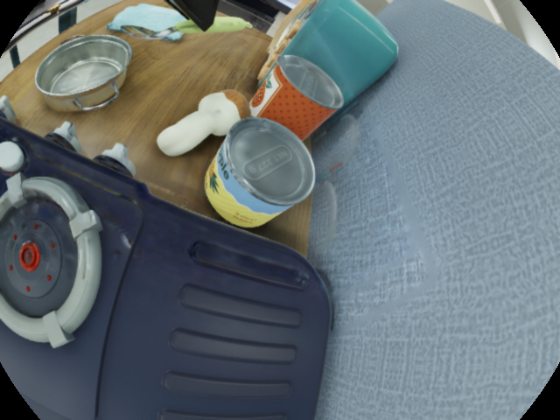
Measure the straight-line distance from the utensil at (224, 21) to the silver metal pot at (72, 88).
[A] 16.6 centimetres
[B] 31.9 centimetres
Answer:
[A] 16.6 centimetres
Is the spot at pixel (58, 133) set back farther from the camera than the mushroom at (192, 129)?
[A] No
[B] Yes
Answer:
[A] No
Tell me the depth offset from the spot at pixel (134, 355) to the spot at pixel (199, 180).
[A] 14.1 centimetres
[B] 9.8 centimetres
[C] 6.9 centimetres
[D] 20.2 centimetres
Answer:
[B] 9.8 centimetres
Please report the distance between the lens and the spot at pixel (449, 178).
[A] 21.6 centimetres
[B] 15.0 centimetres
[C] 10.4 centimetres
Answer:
[C] 10.4 centimetres
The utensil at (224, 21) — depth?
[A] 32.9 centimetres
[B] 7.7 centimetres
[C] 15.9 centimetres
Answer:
[C] 15.9 centimetres
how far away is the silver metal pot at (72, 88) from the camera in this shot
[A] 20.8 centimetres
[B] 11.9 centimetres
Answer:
[B] 11.9 centimetres
